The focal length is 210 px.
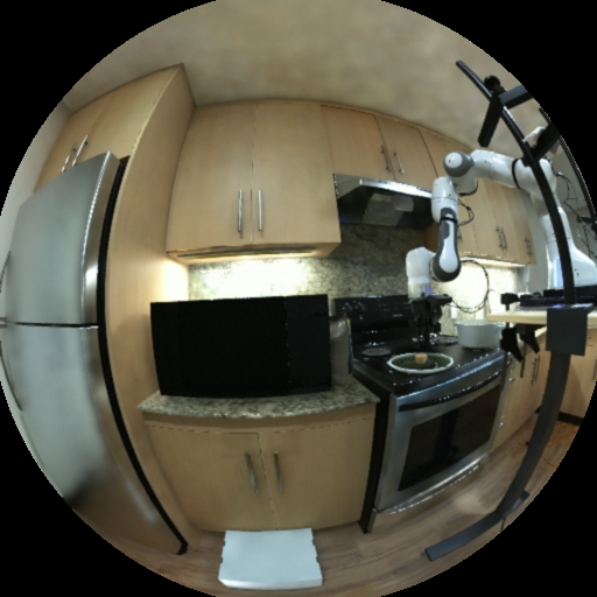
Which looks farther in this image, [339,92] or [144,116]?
[339,92]

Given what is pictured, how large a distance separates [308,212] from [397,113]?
1.143m

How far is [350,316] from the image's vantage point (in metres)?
1.100

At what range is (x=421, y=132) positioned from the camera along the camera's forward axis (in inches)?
41.69

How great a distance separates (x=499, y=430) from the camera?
720 mm

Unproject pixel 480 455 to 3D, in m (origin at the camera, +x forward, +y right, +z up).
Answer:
(0.584, 0.934, -0.802)

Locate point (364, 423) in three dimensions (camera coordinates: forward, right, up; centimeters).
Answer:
(61.3, 22.3, -42.4)

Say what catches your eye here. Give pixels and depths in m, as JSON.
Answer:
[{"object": "oven door", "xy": [415, 437], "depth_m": 0.531}, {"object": "fridge door", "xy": [81, 373], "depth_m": 0.337}, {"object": "cabinet door", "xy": [230, 497], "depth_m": 0.537}, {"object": "refrigerator door", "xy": [63, 240], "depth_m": 0.336}, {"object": "glass lid", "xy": [421, 360], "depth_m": 0.651}]

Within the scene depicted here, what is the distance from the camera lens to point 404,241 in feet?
4.256

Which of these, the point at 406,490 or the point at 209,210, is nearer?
the point at 406,490

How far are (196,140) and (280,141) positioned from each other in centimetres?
47.6

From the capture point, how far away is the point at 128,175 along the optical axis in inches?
18.59

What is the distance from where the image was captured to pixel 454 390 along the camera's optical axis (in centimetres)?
55.8

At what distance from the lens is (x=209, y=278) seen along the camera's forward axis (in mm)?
1136

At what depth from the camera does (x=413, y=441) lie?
0.529m

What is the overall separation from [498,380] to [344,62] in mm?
1791

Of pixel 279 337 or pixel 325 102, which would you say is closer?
pixel 279 337

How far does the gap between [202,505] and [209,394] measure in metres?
0.553
